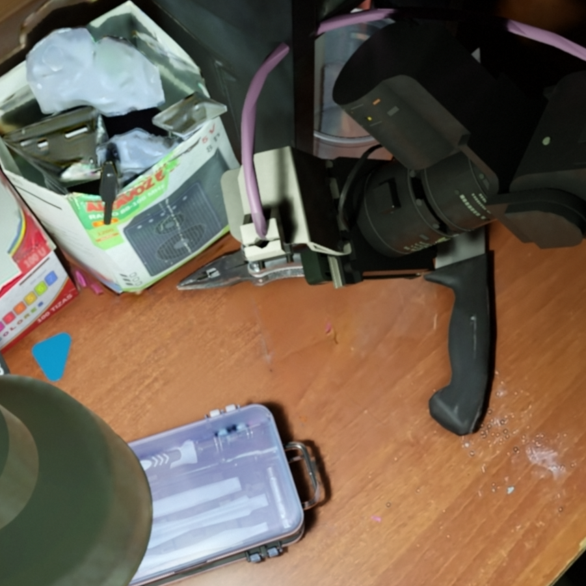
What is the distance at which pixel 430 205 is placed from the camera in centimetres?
58.8

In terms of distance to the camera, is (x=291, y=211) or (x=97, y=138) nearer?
(x=291, y=211)

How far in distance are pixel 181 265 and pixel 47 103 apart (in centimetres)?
16.7

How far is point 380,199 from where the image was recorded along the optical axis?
599 mm

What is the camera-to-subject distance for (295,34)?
548 millimetres

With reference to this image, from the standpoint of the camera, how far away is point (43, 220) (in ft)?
2.260

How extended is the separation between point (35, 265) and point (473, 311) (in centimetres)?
30.8

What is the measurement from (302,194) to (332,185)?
46mm

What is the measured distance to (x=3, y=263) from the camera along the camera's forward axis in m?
0.682

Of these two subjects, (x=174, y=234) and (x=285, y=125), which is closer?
(x=285, y=125)

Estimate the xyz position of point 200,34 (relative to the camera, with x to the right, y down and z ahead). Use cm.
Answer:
(-6.0, -16.7, 65.8)

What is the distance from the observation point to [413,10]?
0.571 meters

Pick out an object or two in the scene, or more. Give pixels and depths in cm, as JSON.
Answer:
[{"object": "tool box", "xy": [242, 489], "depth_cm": 66.5}, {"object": "knife", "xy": [472, 291], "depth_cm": 74.2}]

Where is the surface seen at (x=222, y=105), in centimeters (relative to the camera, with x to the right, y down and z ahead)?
(-4.3, -11.4, 62.2)

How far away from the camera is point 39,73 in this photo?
25.59 inches

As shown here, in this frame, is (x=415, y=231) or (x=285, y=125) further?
(x=285, y=125)

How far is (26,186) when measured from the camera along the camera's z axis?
25.04 inches

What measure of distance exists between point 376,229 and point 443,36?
0.140 metres
